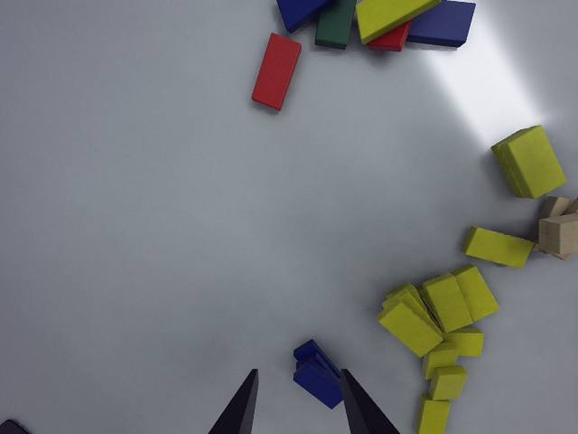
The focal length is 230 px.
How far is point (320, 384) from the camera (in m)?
0.182
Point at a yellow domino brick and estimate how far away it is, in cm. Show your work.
Pixel: (444, 301)
Opposite edges: (437, 277), (457, 328)
Size in the image = √((457 − 437)² + (328 − 277)²) = 55 px
Real size ≈ 4.2 cm
Distance = focal length × real size / size in the image = 230 × 4.2 / 55 = 17.6 cm
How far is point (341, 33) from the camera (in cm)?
14.3
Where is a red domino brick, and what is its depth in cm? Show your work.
Pixel: (275, 54)
Opposite edges: (261, 66), (292, 77)
Size in the image = √((292 − 261)² + (77 − 66)²) = 33 px
Real size ≈ 2.2 cm
Distance = focal length × real size / size in the image = 230 × 2.2 / 33 = 15.3 cm
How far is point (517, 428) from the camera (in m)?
0.204
